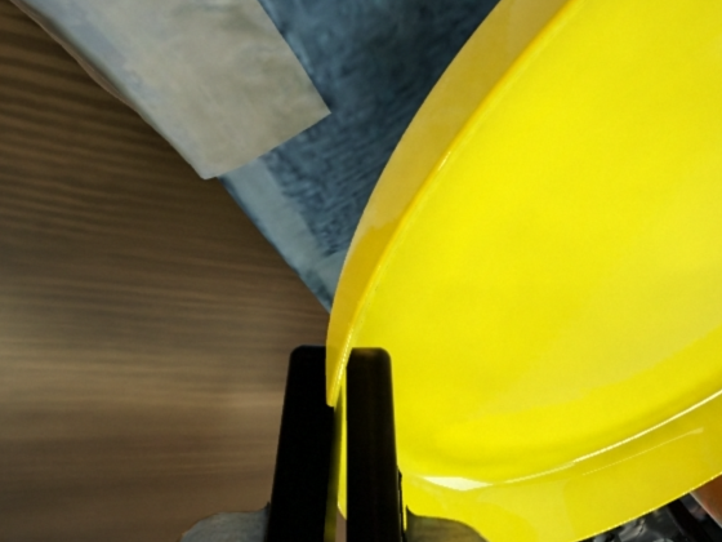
Operator: Distance of point (x=228, y=451) from the lens?
1. 23.9 centimeters
2. 12.3 centimeters
Robot: 1.
Operator: What is the Euclidean distance between point (x=102, y=336) and point (x=72, y=107)?
1. 6.3 centimeters
2. 12.3 centimeters
Robot: 1.
Operator: dist point (x=228, y=451) to point (x=448, y=378)?
1. 11.2 centimeters
2. 6.6 centimeters
3. 19.0 centimeters
4. 3.9 centimeters
Robot: 1.
Operator: Looking at this photo, would you say point (x=31, y=230) is nearer to the camera than point (x=677, y=145)?
1. No
2. Yes
Robot: 1.
